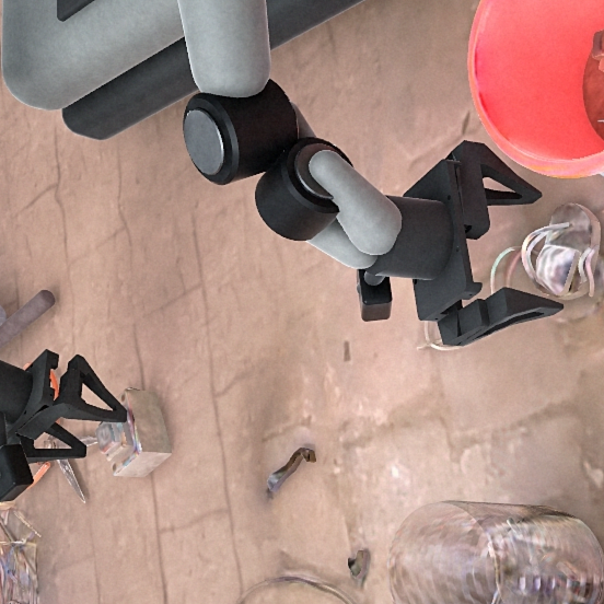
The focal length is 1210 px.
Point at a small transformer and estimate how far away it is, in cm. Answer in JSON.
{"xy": [135, 438], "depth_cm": 123.1}
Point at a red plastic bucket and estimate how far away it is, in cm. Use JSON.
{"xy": [519, 10], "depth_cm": 86.1}
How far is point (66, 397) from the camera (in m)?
1.147
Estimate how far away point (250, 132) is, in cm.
79.9
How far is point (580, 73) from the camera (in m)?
0.900
